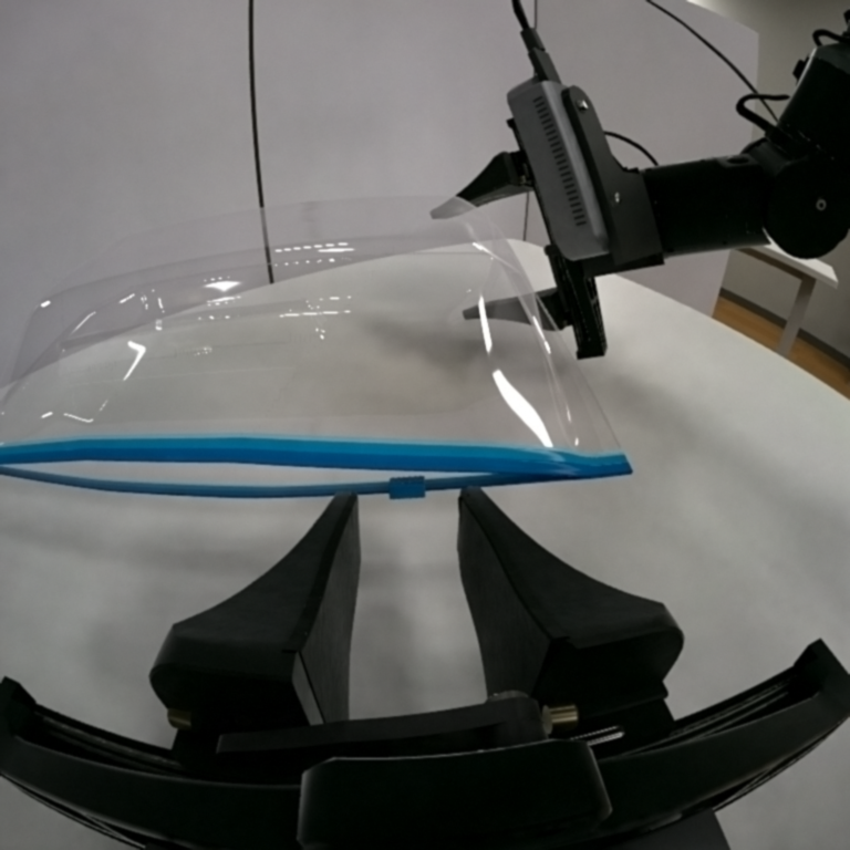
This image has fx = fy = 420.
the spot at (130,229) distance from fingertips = 38.9 cm
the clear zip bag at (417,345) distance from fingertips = 5.4 cm
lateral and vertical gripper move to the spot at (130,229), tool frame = 25.5 cm to the left, 12.2 cm up
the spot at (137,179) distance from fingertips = 39.5 cm
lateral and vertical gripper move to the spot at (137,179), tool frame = 24.2 cm to the left, 16.9 cm up
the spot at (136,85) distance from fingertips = 42.7 cm
